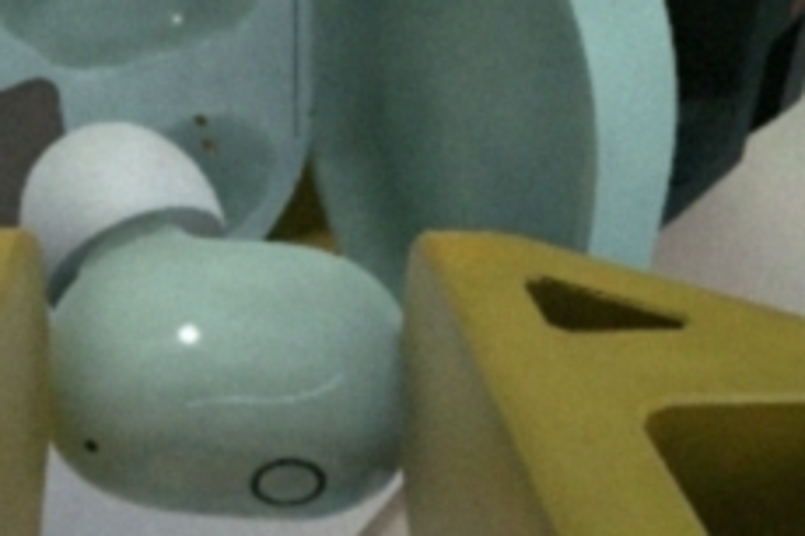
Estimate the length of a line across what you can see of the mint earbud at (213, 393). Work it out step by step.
Actual size ≈ 1.9 cm
Opposite edges: (213, 197), (213, 518)
Size in pixels = 518 - 197 = 321 px
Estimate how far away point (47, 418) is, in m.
0.08
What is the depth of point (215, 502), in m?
0.08
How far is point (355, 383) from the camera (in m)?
0.08
